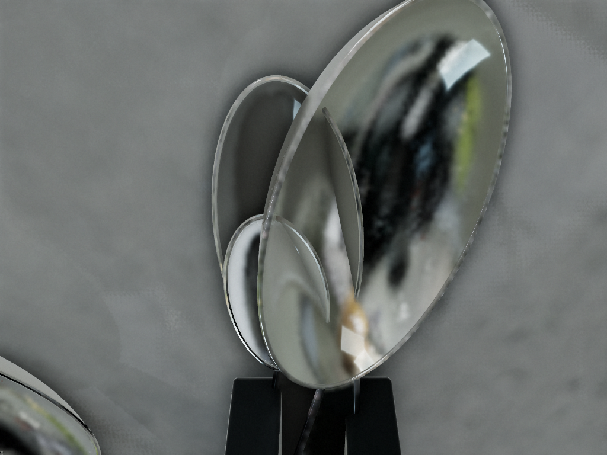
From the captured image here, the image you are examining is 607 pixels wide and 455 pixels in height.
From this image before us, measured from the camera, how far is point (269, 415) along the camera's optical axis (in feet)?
0.29

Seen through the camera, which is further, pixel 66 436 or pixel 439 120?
pixel 66 436

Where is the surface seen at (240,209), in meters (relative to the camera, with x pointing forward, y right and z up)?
(0.080, -0.008, 0.002)

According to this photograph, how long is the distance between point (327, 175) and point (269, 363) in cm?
2.9

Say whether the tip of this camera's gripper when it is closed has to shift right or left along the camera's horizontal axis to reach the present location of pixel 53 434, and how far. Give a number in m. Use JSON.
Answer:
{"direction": "left", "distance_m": 0.040}

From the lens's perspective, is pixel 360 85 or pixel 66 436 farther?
pixel 66 436

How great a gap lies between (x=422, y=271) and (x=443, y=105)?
0.89 inches

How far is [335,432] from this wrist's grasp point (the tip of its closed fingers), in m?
0.01

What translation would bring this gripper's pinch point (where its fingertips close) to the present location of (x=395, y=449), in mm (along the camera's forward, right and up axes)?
(-17, 11, 1)

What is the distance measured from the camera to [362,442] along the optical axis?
0.08 m

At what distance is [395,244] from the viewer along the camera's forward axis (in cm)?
8.4

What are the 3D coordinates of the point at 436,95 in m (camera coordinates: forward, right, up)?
(0.071, 0.015, 0.015)

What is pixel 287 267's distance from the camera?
79 mm

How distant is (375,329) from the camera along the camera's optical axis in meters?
0.09

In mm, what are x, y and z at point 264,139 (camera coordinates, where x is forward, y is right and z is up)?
(76, -5, 11)

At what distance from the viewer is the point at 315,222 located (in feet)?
0.27

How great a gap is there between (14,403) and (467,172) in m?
0.07

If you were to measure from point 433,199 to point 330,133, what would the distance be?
17 mm

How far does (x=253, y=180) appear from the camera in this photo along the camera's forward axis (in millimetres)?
79

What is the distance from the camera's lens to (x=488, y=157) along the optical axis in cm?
7.2

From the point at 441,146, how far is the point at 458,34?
0.01 m

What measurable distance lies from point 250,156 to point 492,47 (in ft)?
0.10

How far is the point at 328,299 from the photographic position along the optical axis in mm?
82
